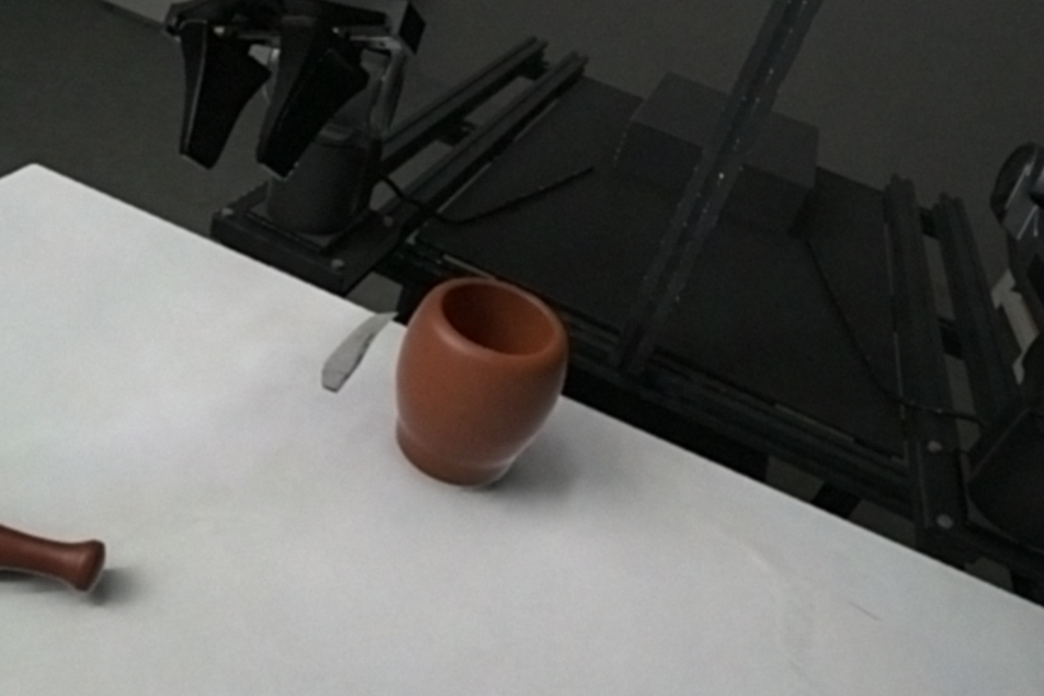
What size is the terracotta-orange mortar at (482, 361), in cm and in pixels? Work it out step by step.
Actual size ≈ 13.0 cm
Edge pixels: (426, 475), (519, 289)
Apparent size = √((519 - 426)² + (475 - 289)²) = 208 px
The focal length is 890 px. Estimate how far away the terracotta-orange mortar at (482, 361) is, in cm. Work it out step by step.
Distance = focal length · actual size / apparent size = 890 · 13.0 / 208 = 55.6 cm
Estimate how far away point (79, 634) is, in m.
0.422
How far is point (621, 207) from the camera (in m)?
1.042
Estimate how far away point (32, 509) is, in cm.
47.2
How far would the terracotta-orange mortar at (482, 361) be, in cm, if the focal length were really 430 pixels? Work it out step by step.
Distance = focal length · actual size / apparent size = 430 · 13.0 / 208 = 26.9 cm
